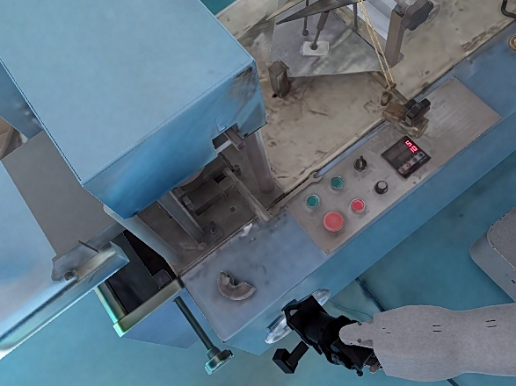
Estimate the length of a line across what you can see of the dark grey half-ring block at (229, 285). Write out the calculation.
Physical size ≈ 7.0 cm
Edge pixels: (218, 280), (249, 296)
Apparent size = √((249 − 218)² + (296 − 280)²) = 35 px
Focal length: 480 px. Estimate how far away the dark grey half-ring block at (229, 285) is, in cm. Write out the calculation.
Depth = focal length × physical size ÷ apparent size = 480 × 7.0 ÷ 35 = 96.0 cm
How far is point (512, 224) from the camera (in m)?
1.434
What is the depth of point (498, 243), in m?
1.420
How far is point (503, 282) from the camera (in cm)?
151.7
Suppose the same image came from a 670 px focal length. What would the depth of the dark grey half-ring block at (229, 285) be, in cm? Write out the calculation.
Depth = focal length × physical size ÷ apparent size = 670 × 7.0 ÷ 35 = 134.0 cm
